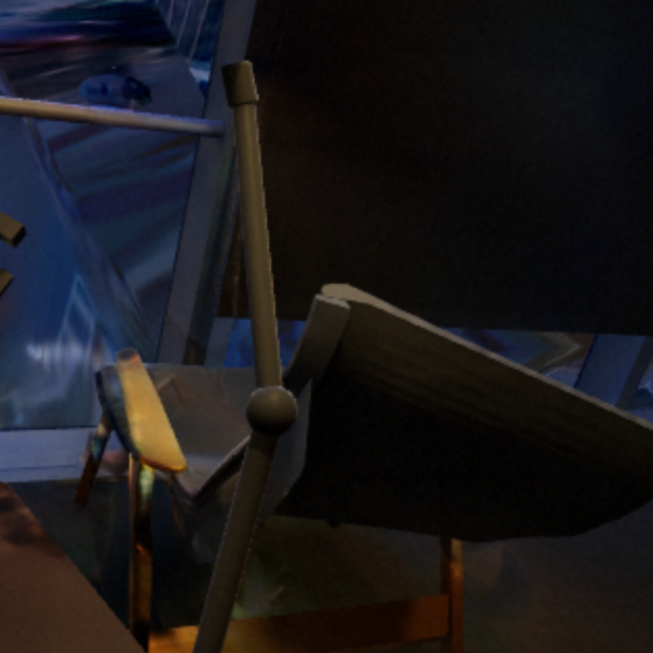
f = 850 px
Q: Compute the depth of the spot at pixel (409, 140) in camera coordinates. Round it.
A: About 205 cm.
Q: Compute the depth of the spot at pixel (232, 422) in camera coordinates. Round it.
A: About 182 cm.
Q: Compute the depth of the spot at pixel (265, 3) in camera coordinates. Round it.
A: About 174 cm.
Q: Compute the depth of the spot at pixel (510, 316) in camera coordinates. Round it.
A: About 248 cm.
